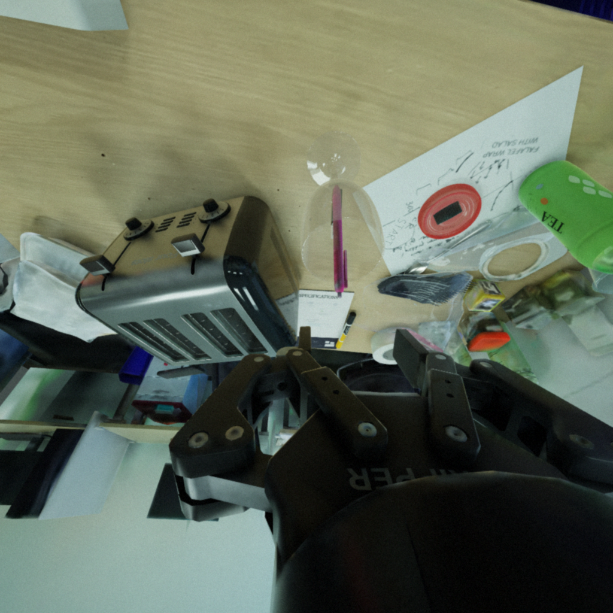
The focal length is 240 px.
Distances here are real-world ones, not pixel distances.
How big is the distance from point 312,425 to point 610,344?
2.218 ft

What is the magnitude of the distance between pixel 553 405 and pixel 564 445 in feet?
0.067

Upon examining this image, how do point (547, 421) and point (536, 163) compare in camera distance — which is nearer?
point (547, 421)

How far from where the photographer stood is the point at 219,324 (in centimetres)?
36.1

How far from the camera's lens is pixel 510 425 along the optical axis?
9.9cm

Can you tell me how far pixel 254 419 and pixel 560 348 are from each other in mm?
749

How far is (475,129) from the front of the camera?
1.044 ft

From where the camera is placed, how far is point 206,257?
304mm

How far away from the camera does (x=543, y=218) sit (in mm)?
336

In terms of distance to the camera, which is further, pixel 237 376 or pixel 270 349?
pixel 270 349

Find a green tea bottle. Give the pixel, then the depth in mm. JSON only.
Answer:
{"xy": [569, 208], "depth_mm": 302}

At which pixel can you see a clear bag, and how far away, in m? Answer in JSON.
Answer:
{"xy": [521, 225], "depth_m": 0.413}

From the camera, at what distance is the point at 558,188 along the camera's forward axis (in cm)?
31.9

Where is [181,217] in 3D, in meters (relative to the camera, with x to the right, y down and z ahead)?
(-0.203, -0.146, 0.392)

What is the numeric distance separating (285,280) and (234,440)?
0.368 metres

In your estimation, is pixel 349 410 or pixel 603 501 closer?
pixel 603 501

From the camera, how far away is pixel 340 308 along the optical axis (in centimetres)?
62.4

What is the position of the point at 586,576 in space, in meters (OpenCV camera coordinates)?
(0.030, 0.028, 0.025)

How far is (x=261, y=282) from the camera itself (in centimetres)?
32.2
